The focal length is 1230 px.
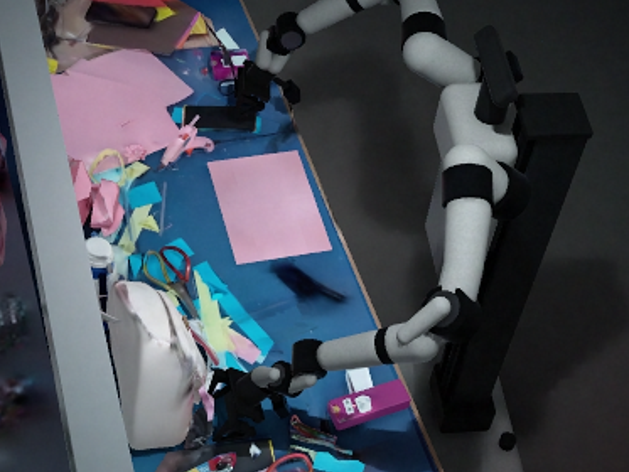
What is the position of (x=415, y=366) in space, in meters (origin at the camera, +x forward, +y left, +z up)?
(3.129, -0.258, -0.334)

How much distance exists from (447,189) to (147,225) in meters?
0.80

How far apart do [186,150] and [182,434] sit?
73.1 cm

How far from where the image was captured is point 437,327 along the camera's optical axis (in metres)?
2.02

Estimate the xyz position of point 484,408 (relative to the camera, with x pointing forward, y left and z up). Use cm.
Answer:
(296.6, -41.3, -41.9)

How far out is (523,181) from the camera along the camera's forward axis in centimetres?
217.0

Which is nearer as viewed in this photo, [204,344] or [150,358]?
[150,358]

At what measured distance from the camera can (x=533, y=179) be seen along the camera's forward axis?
2.34 m

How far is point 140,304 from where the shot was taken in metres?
2.18

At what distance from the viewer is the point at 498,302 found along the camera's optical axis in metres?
2.65

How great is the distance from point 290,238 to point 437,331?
27.22 inches

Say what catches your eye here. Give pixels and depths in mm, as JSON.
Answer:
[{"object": "pink paper sheet", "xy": [275, 218], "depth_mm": 2678}, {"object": "cream backpack", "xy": [155, 386], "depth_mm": 2178}]

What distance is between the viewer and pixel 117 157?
274.1 centimetres

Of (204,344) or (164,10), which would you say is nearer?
(204,344)

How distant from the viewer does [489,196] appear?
81.78 inches

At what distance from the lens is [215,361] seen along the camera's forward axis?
2.33 metres

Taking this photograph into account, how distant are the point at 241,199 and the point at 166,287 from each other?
11.63 inches

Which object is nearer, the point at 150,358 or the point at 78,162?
the point at 150,358
